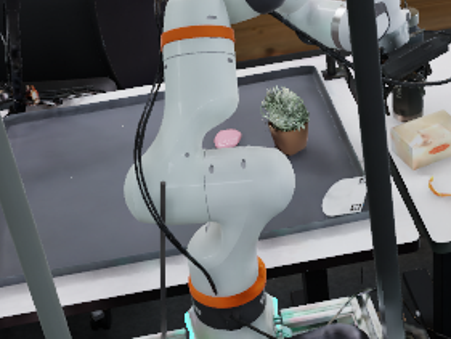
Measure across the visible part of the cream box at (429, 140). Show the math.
Actual size ≈ 10.5 cm
Edges: (421, 117), (437, 162)
Apparent size = sqrt((437 - 421)^2 + (162 - 117)^2) = 48 px
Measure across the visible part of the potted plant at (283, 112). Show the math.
Actual size ≈ 14.9 cm
Edges: (272, 89), (301, 150)
Apparent size = sqrt((301 - 272)^2 + (150 - 89)^2) = 68 px
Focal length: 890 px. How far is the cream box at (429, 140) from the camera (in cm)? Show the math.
Distance from the camera = focal length * actual size / apparent size = 890 * 10.5 / 48 = 194.7 cm
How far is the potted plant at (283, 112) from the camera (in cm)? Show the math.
Distance from the camera = focal length * actual size / apparent size = 890 * 14.9 / 68 = 195.0 cm
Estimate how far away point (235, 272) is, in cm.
136.4
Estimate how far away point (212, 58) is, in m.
1.318
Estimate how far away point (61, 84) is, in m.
2.784
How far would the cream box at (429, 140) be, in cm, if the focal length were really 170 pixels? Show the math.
Distance from the camera = focal length * actual size / apparent size = 170 * 10.5 / 48 = 37.2 cm
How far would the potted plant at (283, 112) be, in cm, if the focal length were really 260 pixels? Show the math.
Distance from the camera = focal length * actual size / apparent size = 260 * 14.9 / 68 = 57.0 cm
